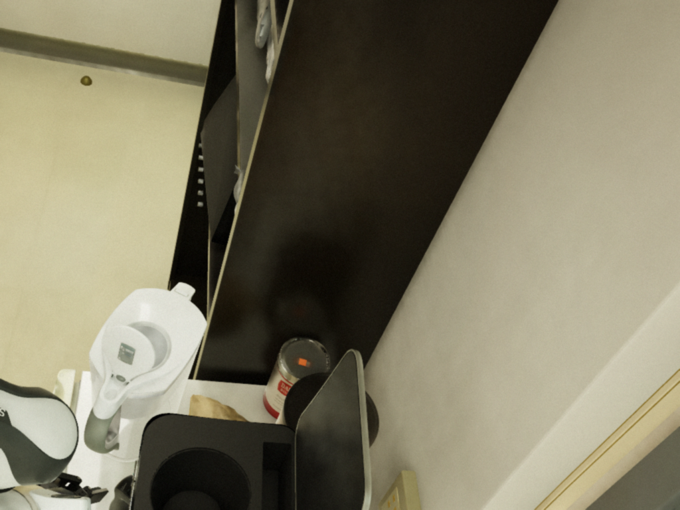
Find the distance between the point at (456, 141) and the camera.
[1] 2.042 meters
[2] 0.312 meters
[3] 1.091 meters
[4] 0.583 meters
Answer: 3
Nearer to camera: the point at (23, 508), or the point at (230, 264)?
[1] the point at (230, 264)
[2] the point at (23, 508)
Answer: 2
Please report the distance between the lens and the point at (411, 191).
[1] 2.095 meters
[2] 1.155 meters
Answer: 2
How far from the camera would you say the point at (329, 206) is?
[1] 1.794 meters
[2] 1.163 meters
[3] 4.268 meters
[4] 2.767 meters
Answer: 2
